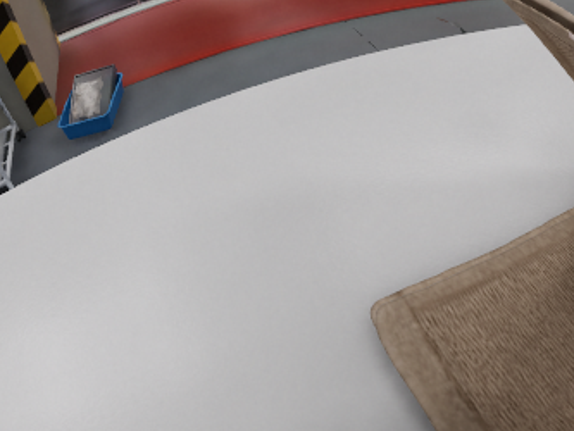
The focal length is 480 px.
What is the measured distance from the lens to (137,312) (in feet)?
0.72

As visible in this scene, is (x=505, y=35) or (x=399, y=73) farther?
(x=505, y=35)

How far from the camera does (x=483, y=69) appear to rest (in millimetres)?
320

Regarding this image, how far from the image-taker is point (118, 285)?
0.763ft

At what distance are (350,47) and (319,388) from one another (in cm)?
185.7

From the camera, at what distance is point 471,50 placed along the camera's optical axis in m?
0.34

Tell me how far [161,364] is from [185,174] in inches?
4.60

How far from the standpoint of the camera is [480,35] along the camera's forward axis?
355mm

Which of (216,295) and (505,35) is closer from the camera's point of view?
(216,295)

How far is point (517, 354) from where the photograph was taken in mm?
176

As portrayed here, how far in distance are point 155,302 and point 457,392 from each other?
0.467 ft

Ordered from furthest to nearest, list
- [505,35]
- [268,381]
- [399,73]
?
[505,35] > [399,73] > [268,381]

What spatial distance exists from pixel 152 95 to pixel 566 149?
5.749ft

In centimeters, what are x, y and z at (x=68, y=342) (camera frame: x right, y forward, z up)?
(-10.9, 21.5, -5.7)

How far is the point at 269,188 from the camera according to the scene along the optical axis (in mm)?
261

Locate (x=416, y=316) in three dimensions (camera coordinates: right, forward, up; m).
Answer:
(0.054, 0.194, -0.042)

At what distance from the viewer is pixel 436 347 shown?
7.20 inches

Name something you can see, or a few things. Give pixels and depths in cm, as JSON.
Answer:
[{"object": "blue bin", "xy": [81, 126], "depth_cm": 165.4}]
